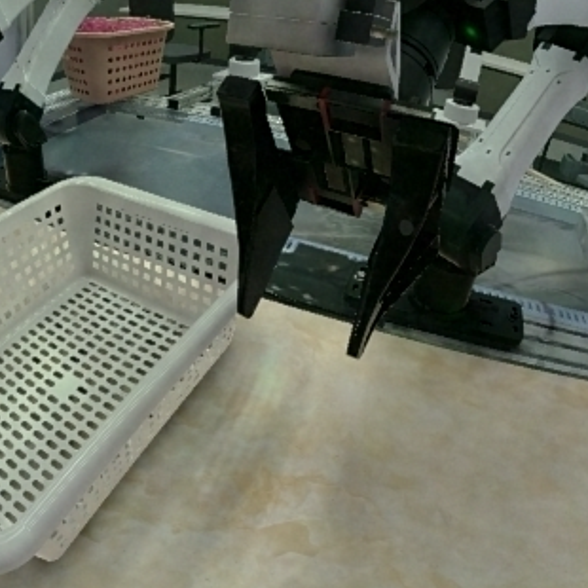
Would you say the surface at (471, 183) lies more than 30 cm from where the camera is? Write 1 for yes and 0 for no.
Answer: 1
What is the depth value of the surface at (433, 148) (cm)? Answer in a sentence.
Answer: The estimated depth of the surface at (433, 148) from the camera is 17.0 cm.
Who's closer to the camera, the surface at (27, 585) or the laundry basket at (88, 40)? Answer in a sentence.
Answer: Out of the surface at (27, 585) and the laundry basket at (88, 40), closest to the camera is the surface at (27, 585).
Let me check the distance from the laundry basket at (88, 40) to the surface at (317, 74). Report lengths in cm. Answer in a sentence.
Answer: The surface at (317, 74) lies at a distance from the laundry basket at (88, 40) of about 95.4 cm.
